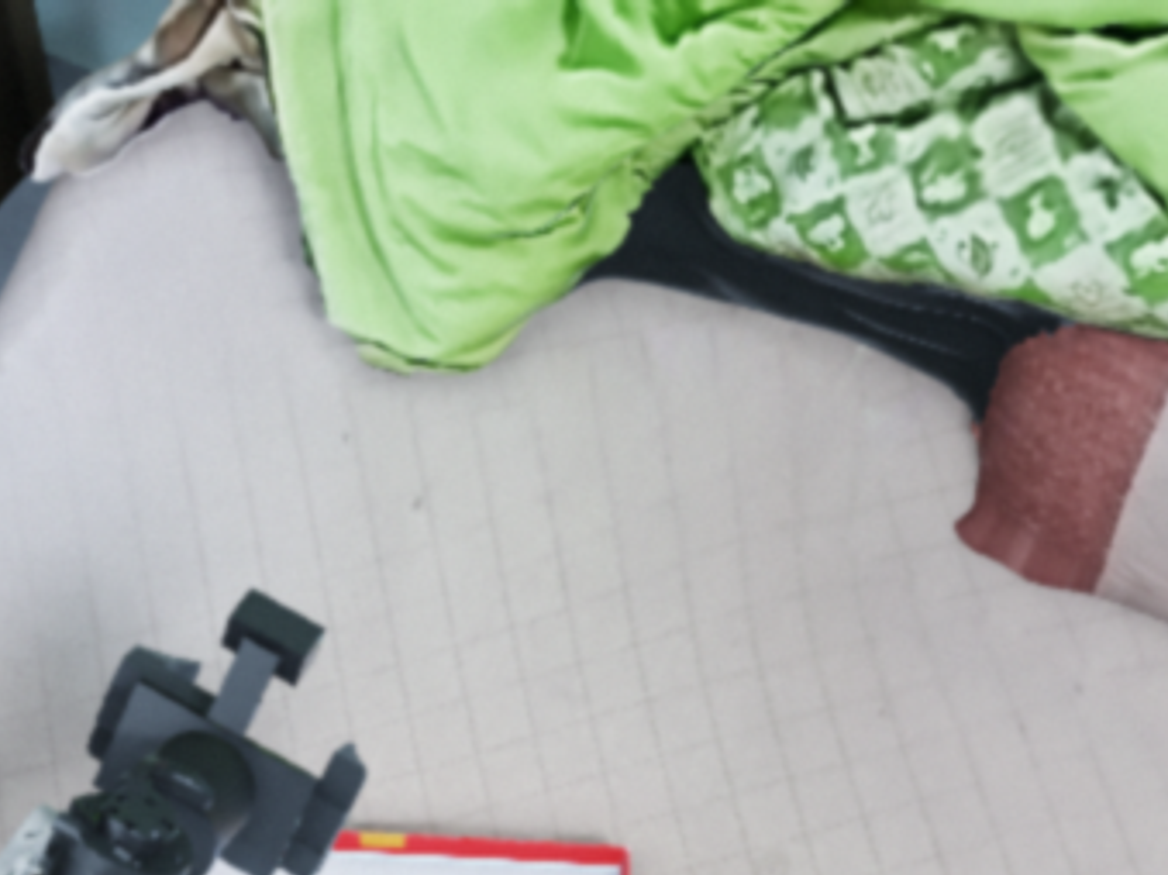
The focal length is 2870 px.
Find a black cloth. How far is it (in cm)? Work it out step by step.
Location: (683, 246)
Opposite edges: (630, 227), (1009, 349)
Apparent size = sqrt((1009 - 630)**2 + (349 - 227)**2) = 398 px
Real size ~ 23.7 cm
Distance from the camera = focal length * real size / apparent size = 2870 * 23.7 / 398 = 170.9 cm
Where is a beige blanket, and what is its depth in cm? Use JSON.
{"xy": [201, 32], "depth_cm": 182.5}
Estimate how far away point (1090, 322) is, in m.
1.611
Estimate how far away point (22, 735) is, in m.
1.702
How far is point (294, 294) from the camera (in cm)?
184.4
